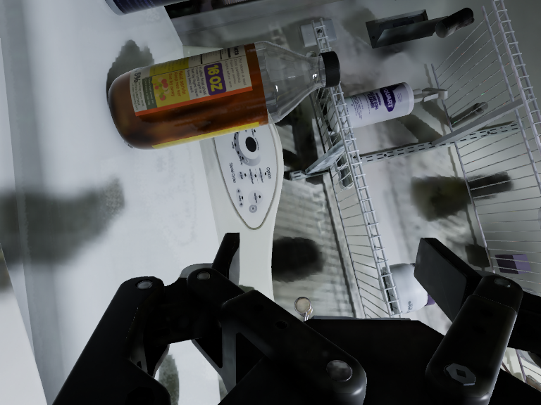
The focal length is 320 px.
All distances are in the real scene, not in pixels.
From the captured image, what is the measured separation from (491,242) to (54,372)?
1.096m

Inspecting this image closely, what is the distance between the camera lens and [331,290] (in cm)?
94.1

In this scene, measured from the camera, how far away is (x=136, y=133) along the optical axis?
0.258 metres

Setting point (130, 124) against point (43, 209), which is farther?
point (130, 124)

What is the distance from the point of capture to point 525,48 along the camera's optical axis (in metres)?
1.004

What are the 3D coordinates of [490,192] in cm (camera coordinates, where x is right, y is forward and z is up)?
(66.4, 96.2, 3.1)

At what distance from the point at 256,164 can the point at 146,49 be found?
12.57 inches

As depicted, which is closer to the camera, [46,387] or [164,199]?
[46,387]

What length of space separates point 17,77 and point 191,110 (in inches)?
4.26

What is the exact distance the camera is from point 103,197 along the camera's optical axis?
0.212 metres

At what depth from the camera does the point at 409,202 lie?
3.159ft

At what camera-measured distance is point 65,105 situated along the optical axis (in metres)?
0.197

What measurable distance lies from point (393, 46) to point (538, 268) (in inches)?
31.55

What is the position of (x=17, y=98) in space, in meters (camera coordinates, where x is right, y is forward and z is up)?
(-0.149, 0.188, 0.061)

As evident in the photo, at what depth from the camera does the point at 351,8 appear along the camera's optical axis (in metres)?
1.028

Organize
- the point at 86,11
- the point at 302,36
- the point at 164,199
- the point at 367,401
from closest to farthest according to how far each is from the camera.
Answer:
the point at 367,401 < the point at 86,11 < the point at 164,199 < the point at 302,36

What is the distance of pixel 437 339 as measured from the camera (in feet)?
0.278
